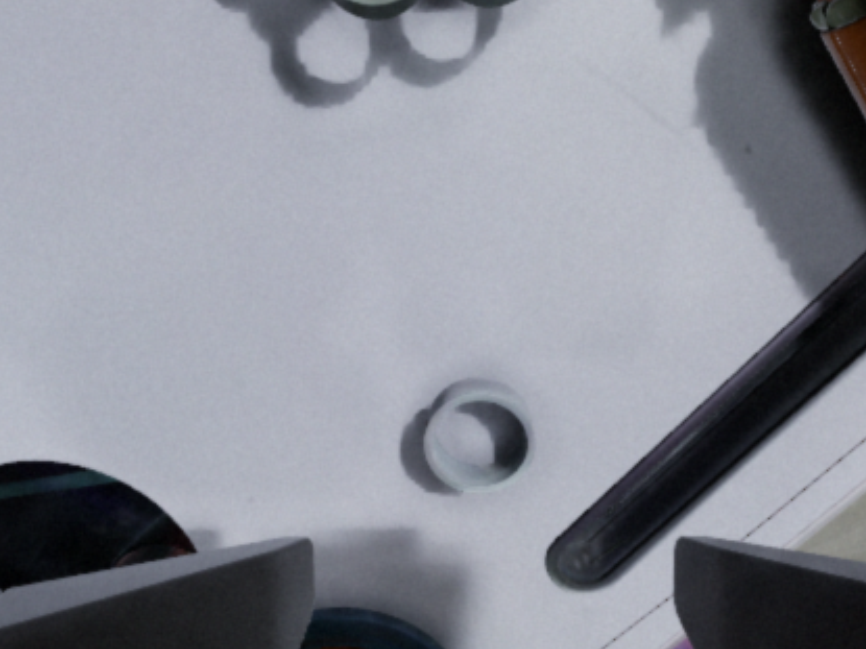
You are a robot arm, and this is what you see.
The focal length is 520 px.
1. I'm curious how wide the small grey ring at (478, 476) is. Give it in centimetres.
Best guess: 2.7 cm.
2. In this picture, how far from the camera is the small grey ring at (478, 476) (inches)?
Looks like 5.2 in.
